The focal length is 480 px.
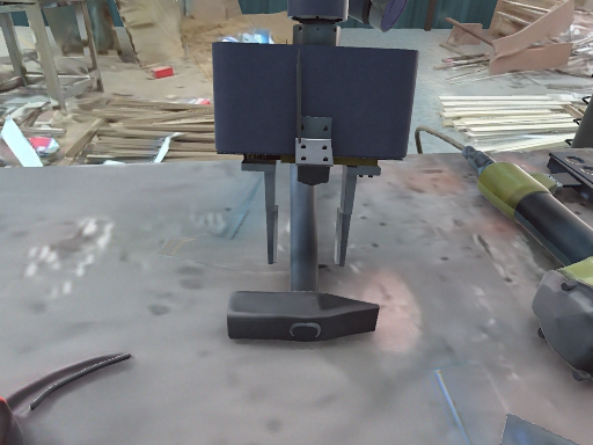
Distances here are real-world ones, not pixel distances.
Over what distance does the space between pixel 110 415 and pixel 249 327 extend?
0.112 m

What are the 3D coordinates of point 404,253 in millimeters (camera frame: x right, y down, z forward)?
(107, 30, 471)

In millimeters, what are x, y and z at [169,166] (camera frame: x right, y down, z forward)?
(-157, -70, 590)

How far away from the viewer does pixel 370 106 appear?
365 mm

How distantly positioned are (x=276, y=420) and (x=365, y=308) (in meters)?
0.106

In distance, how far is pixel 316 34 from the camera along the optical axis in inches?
13.93

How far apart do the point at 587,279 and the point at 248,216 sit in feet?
1.036

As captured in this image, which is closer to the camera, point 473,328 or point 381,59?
point 381,59

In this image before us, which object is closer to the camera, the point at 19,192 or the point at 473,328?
the point at 473,328

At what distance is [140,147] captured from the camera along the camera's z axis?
2077mm

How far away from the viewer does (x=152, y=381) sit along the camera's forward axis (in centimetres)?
34.3

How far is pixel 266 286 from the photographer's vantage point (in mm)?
426

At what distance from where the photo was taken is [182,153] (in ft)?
6.758

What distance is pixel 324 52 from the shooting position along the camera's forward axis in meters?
0.352

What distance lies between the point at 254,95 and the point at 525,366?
0.965 ft

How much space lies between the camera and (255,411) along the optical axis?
32.7 centimetres

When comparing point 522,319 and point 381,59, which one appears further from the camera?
point 522,319

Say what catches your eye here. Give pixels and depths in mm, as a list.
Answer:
- dark hammer [271,322]: 362 mm
- air hose [418,129]: 692 mm
